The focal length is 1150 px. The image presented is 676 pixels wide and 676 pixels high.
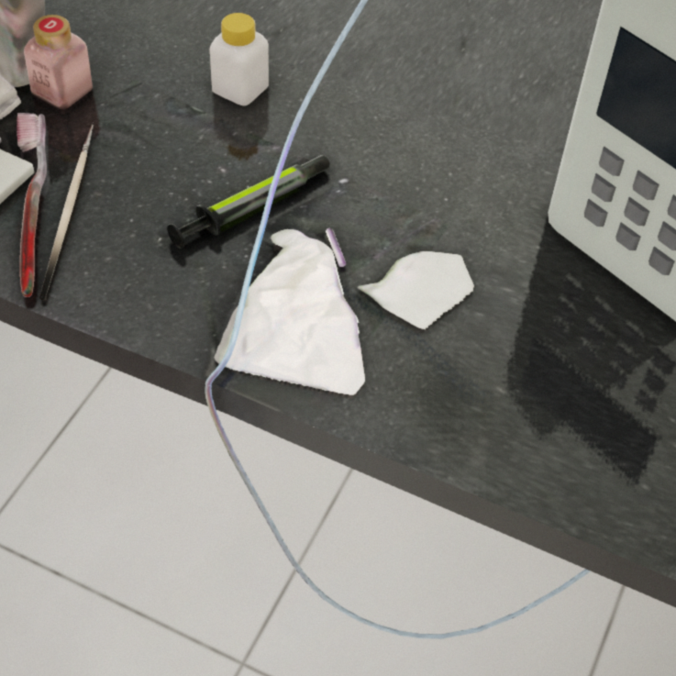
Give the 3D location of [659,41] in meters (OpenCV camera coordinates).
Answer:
(0.196, -0.181, 0.706)

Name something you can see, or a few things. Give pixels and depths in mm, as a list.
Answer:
- crumpled white tissue (276, 324): 801 mm
- light blue cord (307, 579): 915 mm
- pink square bottle (56, 83): 915 mm
- fine brush (77, 175): 883 mm

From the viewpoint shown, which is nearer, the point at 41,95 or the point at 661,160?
the point at 661,160

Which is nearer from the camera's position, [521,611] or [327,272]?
[327,272]

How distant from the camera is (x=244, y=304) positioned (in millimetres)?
785

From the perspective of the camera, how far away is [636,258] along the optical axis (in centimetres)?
82.1

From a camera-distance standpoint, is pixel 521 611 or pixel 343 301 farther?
pixel 521 611

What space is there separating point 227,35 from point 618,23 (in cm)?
32.4

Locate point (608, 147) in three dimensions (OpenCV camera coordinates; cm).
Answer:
(18.4, -13.0, 78.6)

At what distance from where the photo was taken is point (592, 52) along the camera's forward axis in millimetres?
759

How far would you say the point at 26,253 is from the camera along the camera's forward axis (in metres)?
0.824

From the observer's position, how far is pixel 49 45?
898 millimetres

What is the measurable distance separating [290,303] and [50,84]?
0.285 metres

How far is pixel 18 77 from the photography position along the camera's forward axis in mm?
942

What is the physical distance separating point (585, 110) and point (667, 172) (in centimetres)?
7.3

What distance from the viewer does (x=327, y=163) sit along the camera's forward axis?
2.939 ft

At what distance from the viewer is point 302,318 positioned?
2.644ft

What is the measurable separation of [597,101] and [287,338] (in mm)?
262
